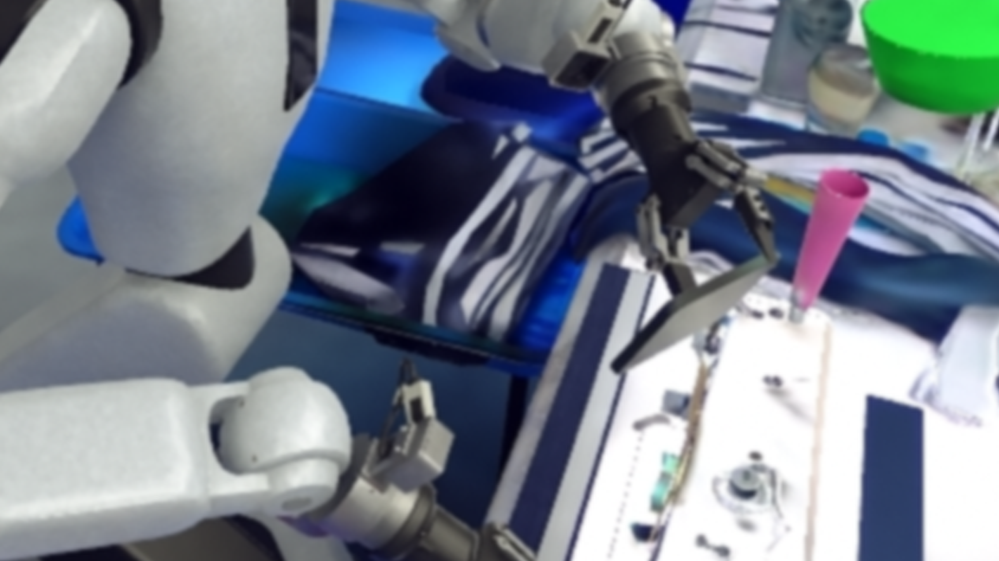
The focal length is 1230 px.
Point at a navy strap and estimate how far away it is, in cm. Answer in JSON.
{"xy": [884, 545], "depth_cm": 113.2}
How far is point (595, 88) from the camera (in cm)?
103.6
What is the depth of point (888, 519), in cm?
115.9
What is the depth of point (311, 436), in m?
0.864
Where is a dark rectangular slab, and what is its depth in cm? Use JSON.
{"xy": [699, 308], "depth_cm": 83.2}
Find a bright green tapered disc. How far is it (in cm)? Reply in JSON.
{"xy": [964, 34], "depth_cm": 149.9}
